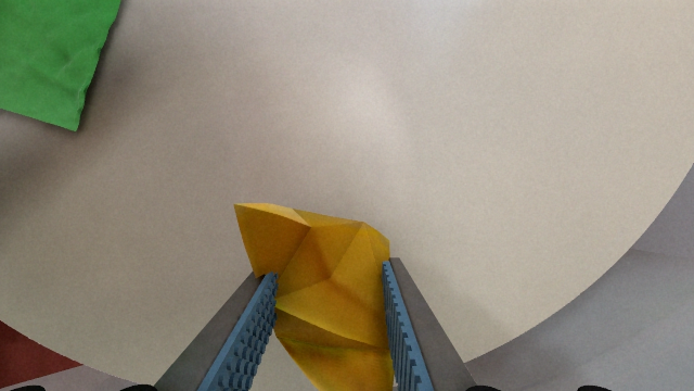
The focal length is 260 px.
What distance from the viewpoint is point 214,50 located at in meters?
0.211

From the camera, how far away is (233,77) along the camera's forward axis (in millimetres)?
210

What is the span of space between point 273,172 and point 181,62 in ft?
0.389

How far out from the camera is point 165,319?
8.08 inches

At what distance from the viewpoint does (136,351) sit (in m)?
0.205

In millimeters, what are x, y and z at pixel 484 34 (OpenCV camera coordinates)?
(114, -133, 212)

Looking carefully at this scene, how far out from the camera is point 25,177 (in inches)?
8.19

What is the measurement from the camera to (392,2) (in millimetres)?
212

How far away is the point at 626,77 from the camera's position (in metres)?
0.211

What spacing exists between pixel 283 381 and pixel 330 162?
0.180 m

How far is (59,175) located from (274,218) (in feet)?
0.782

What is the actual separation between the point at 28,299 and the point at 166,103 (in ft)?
0.629

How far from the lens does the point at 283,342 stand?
0.110 meters

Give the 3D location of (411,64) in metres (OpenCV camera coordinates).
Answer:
(0.053, -0.108, 0.211)

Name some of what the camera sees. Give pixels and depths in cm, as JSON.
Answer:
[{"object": "yellow folded paper", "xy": [312, 267], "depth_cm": 11.1}]
